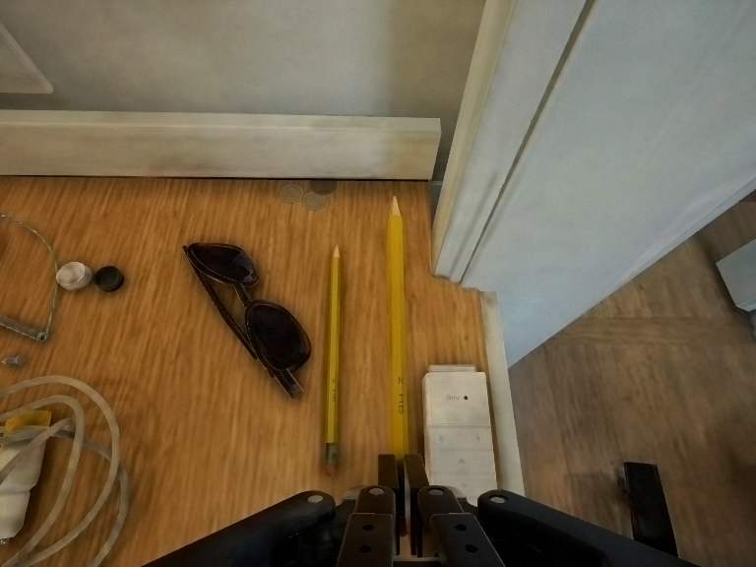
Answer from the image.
Hey, is the long yellow pencil @ [333, 419] within 3.2 in of your fingertips right now? Yes or no?
No
how far r the fingers from the small round cap @ [110, 282]
10.9 in
If I'm looking through this camera, how far away is the small whitish cylinder @ [66, 278]?
12.3 in
Homework: in the wrist camera image, how far above or below the gripper axis is the small whitish cylinder @ [66, 278]?
Up 3.9 in
Checking alignment with the small whitish cylinder @ [66, 278]: does the arm go left or right?
Left
Required end-effector translation to the black sunglasses @ [275, 350]?
Left 3.3 in, up 1.8 in, forward 4.5 in
Figure out the distance from the fingertips to the tangled cables @ [30, 429].
9.3 in
